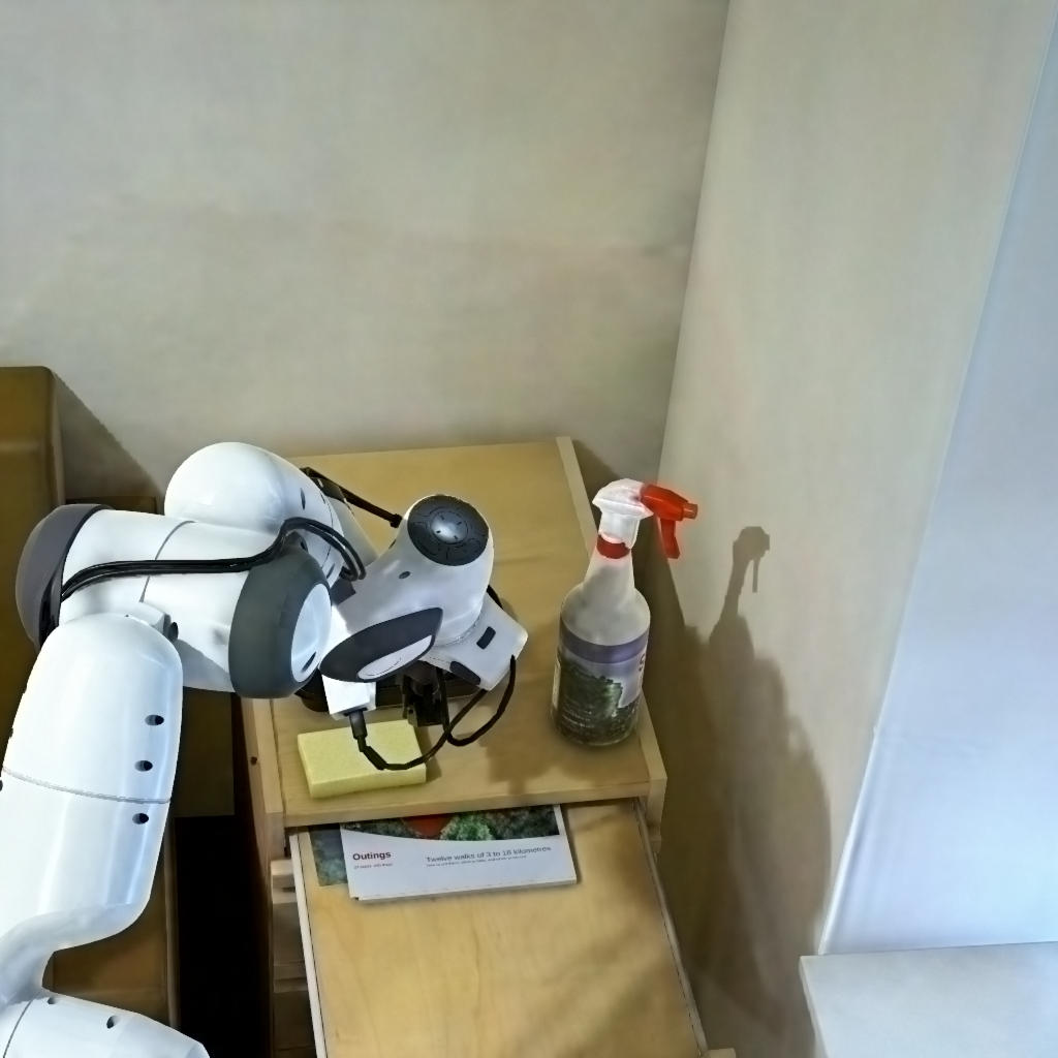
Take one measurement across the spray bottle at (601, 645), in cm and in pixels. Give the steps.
True span ≈ 8.6 cm
Opposite edges: (558, 642), (646, 650)
Span in pixels = √((646 - 558)² + (650 - 642)²) = 88 px
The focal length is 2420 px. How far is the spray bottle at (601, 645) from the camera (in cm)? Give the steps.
Depth = focal length · true span / span in pixels = 2420 · 8.6 / 88 = 236.5 cm
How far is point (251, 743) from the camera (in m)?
2.48
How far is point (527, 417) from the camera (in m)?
2.73
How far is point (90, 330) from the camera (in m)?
2.57
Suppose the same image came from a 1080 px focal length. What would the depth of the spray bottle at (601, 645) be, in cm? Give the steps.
Depth = focal length · true span / span in pixels = 1080 · 8.6 / 88 = 105.5 cm
